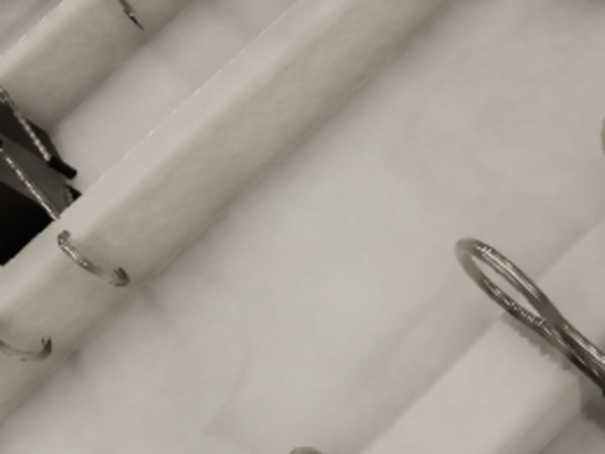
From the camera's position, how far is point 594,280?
0.071 meters

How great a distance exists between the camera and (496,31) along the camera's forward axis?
142 millimetres

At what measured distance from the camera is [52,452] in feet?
0.463

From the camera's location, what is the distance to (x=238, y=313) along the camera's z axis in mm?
135

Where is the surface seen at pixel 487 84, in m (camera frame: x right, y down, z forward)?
(0.052, -0.036, 0.134)

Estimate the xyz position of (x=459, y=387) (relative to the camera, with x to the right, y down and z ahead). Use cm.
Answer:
(2.5, 2.5, 7.3)

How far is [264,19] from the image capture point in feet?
0.652

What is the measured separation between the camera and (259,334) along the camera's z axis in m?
0.128

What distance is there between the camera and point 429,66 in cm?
14.7

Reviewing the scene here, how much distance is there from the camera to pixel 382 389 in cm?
10.5

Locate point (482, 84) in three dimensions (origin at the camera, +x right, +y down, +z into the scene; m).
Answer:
(0.051, -0.036, 0.134)

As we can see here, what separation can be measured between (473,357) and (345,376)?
4.2 cm

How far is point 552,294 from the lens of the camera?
0.073m
